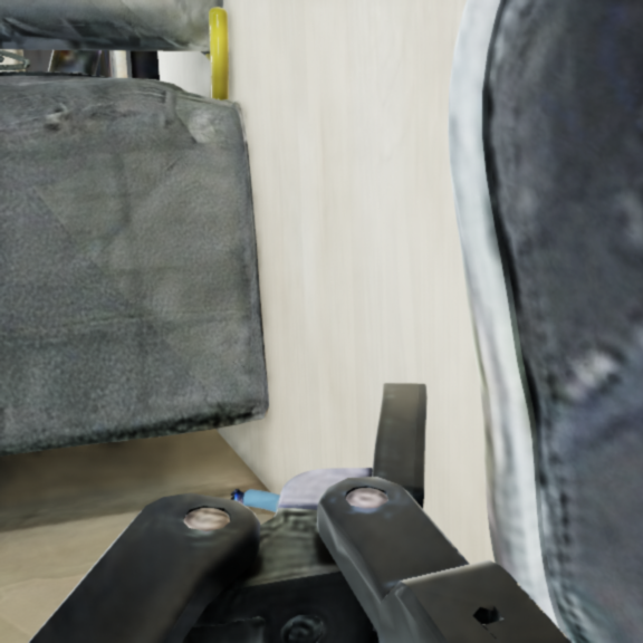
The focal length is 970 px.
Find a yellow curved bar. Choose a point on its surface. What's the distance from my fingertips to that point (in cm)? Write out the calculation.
Where the fingertips would meet: pixel (596, 432), depth ≈ 16.8 cm
Yellow curved bar: pixel (219, 59), depth ≈ 70.5 cm
Ahead = object depth - fingertip depth = 70.5 - 16.8 = 53.7 cm
Right of the fingertips ≈ -18.0 cm
Down from the fingertips ≈ -20.9 cm
Total distance = sqrt(ahead^2 + right^2 + down^2) = sqrt(53.7^2 + (-18.0)^2 + (-20.9)^2) = 60.4 cm
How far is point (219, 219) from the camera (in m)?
0.692
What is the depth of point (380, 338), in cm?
51.0
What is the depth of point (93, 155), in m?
0.654
